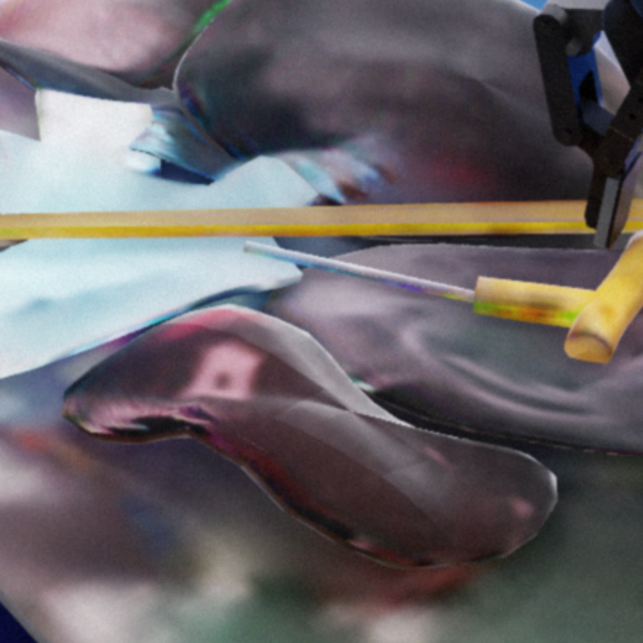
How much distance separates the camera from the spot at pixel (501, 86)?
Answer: 1124 millimeters
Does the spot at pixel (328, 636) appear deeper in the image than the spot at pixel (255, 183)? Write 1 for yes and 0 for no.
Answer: 0
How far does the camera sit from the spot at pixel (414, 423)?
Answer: 1014 millimeters
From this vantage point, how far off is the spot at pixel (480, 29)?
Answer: 1162 millimeters
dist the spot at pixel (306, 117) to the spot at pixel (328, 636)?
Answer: 270 millimeters
